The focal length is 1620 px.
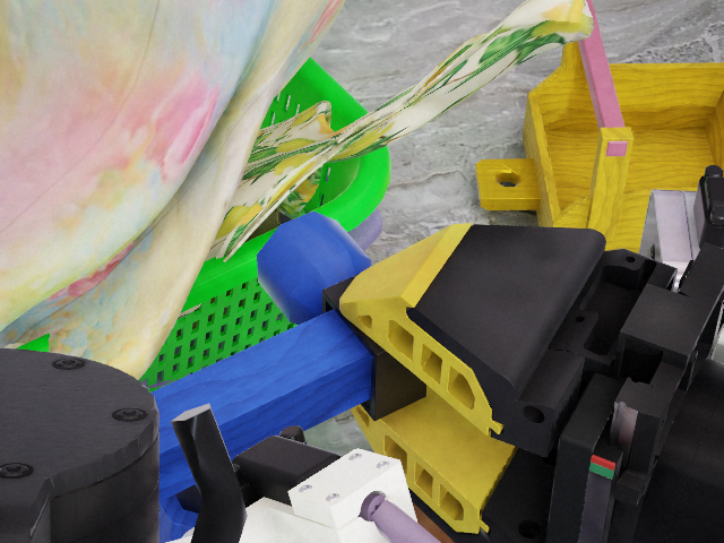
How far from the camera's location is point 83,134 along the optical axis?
0.60 m

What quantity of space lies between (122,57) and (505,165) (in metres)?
0.28

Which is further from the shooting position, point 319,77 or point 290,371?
point 319,77

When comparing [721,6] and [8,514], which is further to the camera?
[721,6]

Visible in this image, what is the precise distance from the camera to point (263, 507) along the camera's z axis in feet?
1.11

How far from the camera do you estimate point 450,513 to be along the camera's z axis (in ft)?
1.52

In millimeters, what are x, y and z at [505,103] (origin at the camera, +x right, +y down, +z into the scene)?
(77, -90, 872)

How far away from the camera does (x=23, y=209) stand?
0.59m

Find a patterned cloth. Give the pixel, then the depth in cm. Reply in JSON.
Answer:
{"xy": [298, 139], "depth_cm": 65.4}

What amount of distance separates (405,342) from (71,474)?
233mm

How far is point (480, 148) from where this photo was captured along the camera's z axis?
845mm

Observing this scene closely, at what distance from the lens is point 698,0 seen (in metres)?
0.94

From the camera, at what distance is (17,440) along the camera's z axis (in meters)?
0.22

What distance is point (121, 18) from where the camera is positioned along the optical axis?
0.58 m

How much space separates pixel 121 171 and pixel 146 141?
1.4cm

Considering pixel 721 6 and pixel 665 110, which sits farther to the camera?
pixel 721 6

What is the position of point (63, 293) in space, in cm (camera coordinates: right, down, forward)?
(-11.2, 0.8, 60.8)

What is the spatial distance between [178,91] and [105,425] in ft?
1.18
